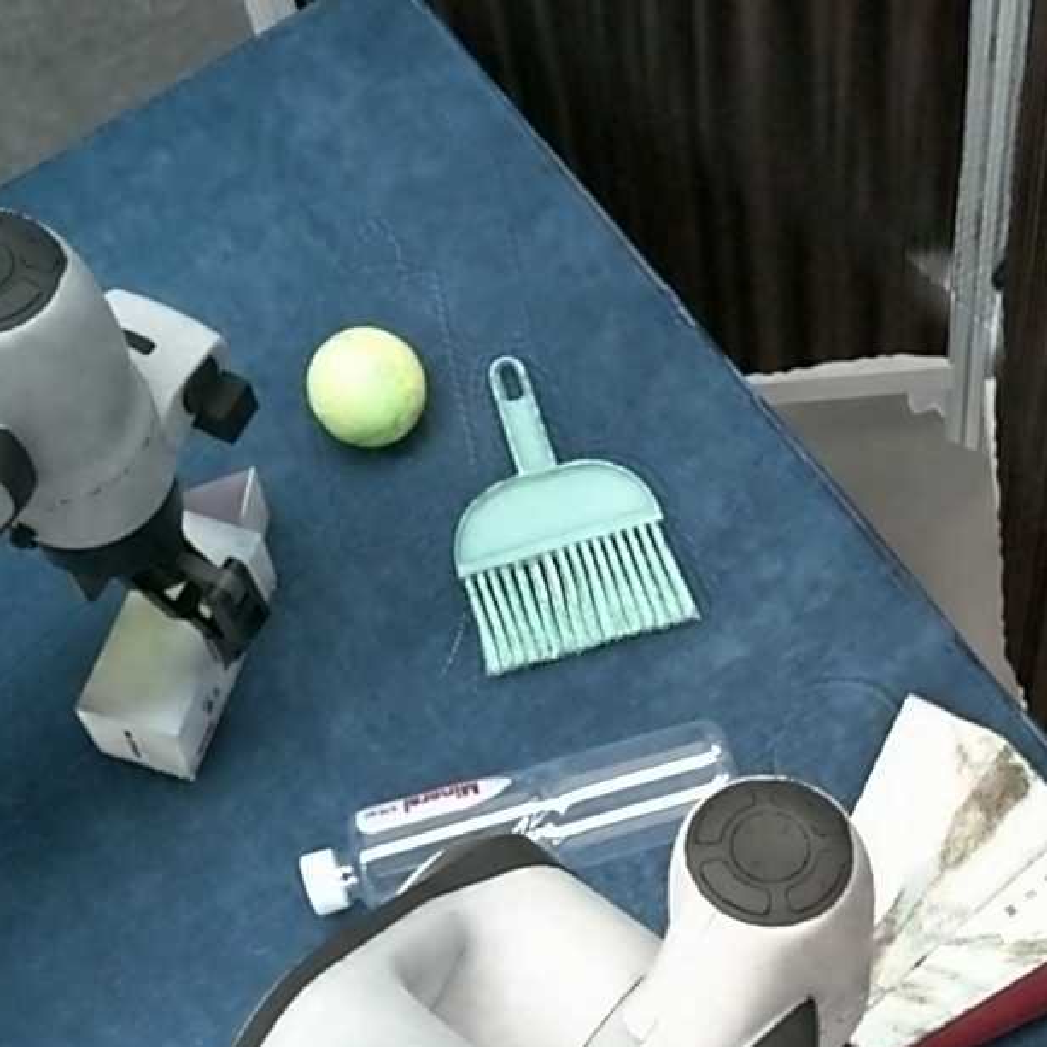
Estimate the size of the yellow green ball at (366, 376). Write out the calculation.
Real span ≈ 6.6 cm
Edge pixels: (366, 327), (366, 445)
Apparent span = 445 − 327 = 118 px
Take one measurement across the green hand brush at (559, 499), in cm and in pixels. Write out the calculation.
Real span ≈ 10.6 cm
Edge pixels: (457, 529), (636, 477)
Apparent span = √((636 − 457)² + (529 − 477)²) = 186 px
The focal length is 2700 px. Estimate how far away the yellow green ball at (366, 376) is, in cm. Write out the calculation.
Distance = focal length × real span / apparent span = 2700 × 6.6 / 118 = 151.0 cm
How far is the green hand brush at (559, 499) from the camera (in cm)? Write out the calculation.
Distance = focal length × real span / apparent span = 2700 × 10.6 / 186 = 153.9 cm
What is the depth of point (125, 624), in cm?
145.2
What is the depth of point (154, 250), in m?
1.608
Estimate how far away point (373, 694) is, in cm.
150.5
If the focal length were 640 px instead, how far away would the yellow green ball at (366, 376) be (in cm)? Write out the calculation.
Distance = focal length × real span / apparent span = 640 × 6.6 / 118 = 35.8 cm
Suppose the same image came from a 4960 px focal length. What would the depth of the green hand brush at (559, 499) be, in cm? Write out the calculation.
Distance = focal length × real span / apparent span = 4960 × 10.6 / 186 = 282.7 cm
